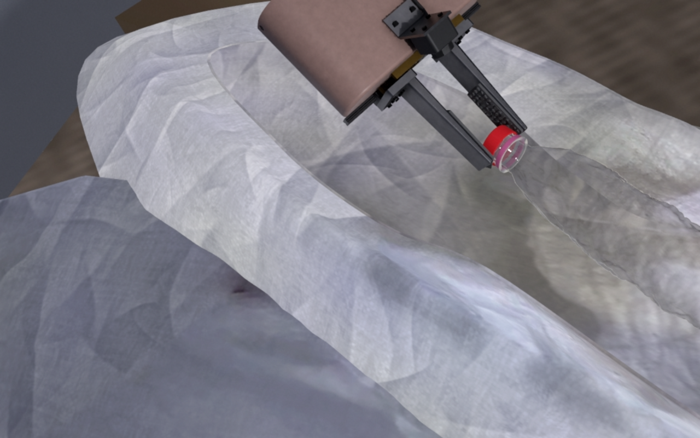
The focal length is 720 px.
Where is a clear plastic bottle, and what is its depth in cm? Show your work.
Position in the image: (601, 216)
Edge pixels: (587, 254), (635, 187)
Span in the image = sqrt((635 - 587)**2 + (254 - 187)**2) = 82 px
Actual span ~ 5.5 cm
Distance = focal length * actual span / span in the image = 720 * 5.5 / 82 = 48.3 cm
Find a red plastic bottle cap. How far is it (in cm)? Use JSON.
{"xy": [492, 139], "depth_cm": 54.1}
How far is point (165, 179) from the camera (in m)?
0.612
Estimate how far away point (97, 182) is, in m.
0.663
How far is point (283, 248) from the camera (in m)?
0.527
